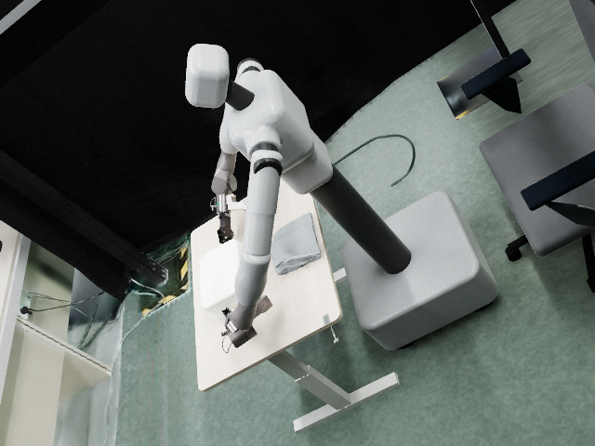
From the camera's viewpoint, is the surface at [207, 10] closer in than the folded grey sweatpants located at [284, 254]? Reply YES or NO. NO
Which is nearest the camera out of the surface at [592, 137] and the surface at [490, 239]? surface at [592, 137]
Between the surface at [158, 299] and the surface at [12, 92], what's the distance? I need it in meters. 1.36
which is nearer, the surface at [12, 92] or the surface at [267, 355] surface at [267, 355]
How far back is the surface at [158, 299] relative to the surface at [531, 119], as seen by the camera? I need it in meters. 1.34
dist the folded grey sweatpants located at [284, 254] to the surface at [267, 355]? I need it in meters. 0.37
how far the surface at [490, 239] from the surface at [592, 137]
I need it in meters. 0.63
